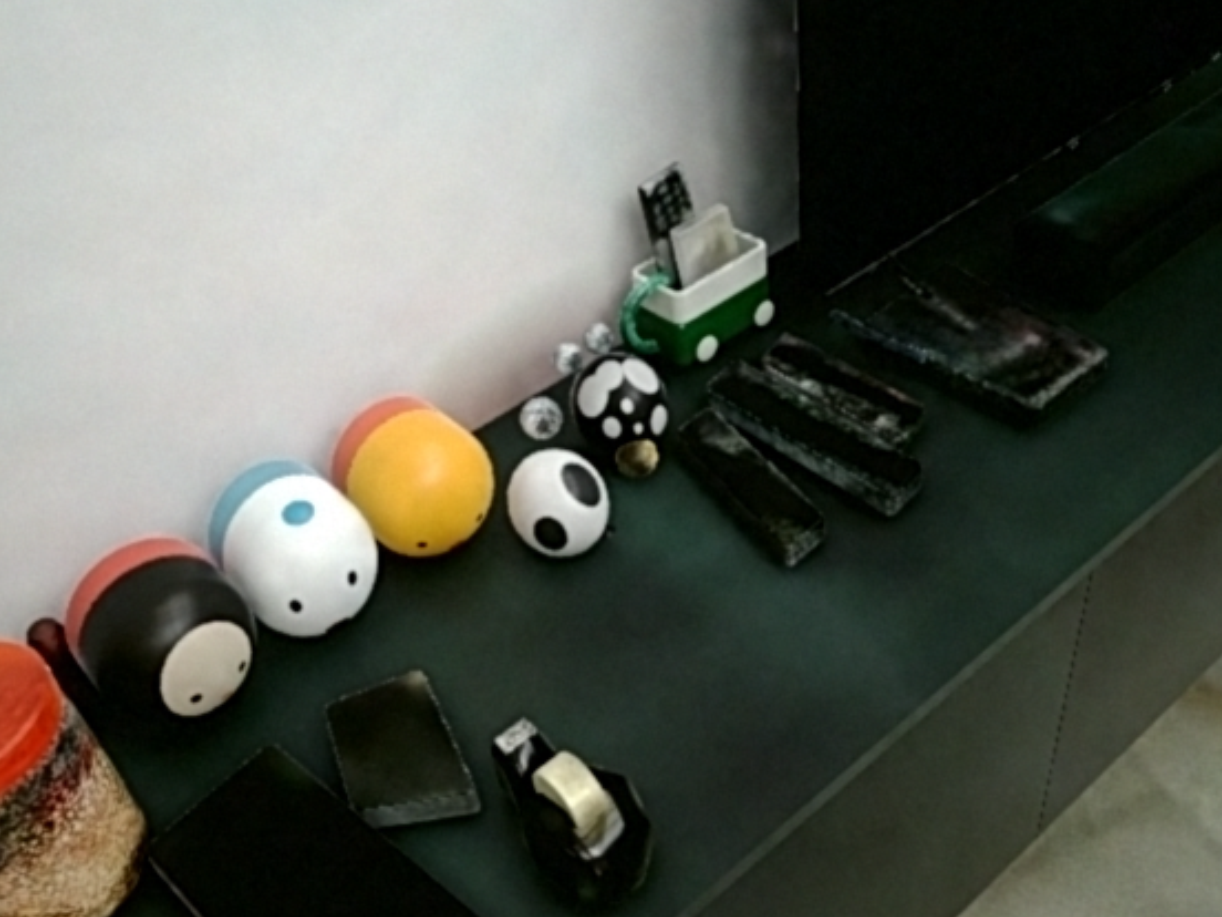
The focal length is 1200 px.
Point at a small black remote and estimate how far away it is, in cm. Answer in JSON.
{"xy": [744, 490], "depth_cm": 88.1}
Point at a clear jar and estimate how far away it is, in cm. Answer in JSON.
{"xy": [74, 831], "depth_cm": 66.2}
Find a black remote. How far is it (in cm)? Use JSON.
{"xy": [864, 452], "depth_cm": 89.0}
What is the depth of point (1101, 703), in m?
0.970
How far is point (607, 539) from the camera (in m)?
0.893
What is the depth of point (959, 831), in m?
0.893
